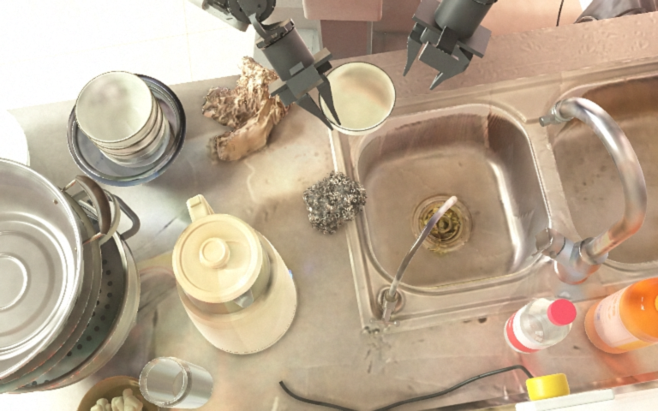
Looking at this photo, would you say the cylindrical container at pixel (162, 376) is nearer to the camera than the brown crumpled rag at pixel (251, 90)?
Answer: Yes.
Range to the cream electric kettle at pixel (247, 308)?
Answer: 34.8in.
Compute the norm of the vector from the cream electric kettle at pixel (247, 308) to the steel wool scrubber at pixel (326, 199).
Answer: 10.1in.
Judging by depth only, is the spot at (403, 389) nearer to the viewer than the orange dish soap bottle at pixel (628, 324)?
Answer: No.
What's the depth to the spot at (189, 306)?
Answer: 35.3in.
